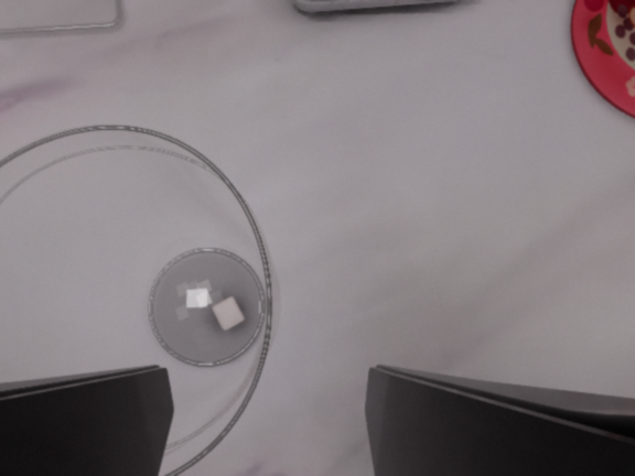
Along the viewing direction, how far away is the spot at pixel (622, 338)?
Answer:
0.275 meters
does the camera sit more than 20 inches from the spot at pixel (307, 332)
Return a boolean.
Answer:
false
